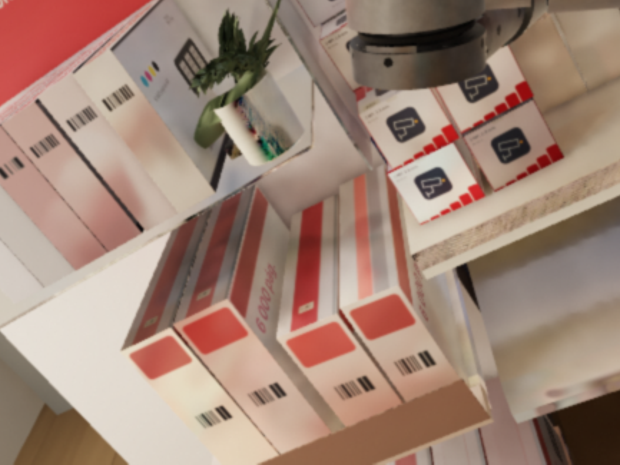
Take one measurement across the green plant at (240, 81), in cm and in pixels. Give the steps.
True span ≈ 19.0 cm
Edges: (231, 17), (253, 165)
Span in the image = √((253 − 231)² + (165 − 17)²) = 150 px
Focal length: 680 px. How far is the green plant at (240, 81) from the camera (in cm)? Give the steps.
Depth = focal length × true span / span in the image = 680 × 19.0 / 150 = 86.1 cm
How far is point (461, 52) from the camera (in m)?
0.350
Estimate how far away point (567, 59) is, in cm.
96.0
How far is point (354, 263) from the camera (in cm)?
101.7
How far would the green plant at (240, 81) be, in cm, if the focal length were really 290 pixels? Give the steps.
Depth = focal length × true span / span in the image = 290 × 19.0 / 150 = 36.7 cm
